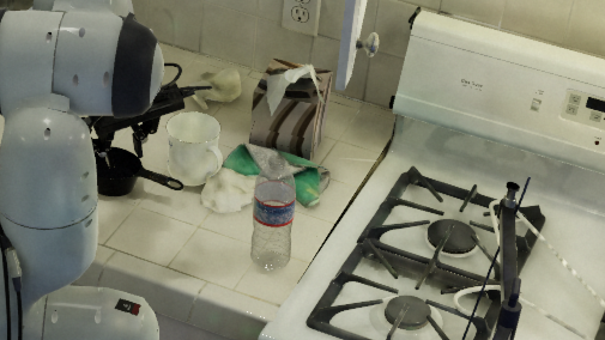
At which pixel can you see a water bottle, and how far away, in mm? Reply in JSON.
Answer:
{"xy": [272, 238], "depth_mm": 2162}

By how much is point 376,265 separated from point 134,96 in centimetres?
85.2

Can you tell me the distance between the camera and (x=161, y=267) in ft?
7.20

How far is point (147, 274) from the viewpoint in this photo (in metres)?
2.17

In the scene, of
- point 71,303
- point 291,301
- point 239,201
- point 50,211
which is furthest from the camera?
point 239,201

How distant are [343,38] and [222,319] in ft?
1.86

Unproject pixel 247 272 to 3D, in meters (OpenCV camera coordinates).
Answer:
(-0.085, 0.158, 2.203)

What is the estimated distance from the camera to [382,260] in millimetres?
2221

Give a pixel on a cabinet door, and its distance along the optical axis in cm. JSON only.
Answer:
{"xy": [356, 16], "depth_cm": 175.3}

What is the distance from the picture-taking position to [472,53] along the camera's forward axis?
7.706 ft

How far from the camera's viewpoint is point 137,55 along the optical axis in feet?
4.95

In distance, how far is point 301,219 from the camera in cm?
232.0

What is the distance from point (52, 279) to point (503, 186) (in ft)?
3.64

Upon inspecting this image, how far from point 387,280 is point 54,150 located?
89.5 centimetres

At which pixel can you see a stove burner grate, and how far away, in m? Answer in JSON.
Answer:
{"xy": [472, 196], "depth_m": 2.411}

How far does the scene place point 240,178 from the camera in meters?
2.37

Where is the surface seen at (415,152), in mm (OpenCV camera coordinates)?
(198, -31, 2510)

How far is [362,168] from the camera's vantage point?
2.45 meters

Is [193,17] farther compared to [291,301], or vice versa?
[193,17]

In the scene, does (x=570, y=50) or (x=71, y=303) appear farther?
(x=570, y=50)
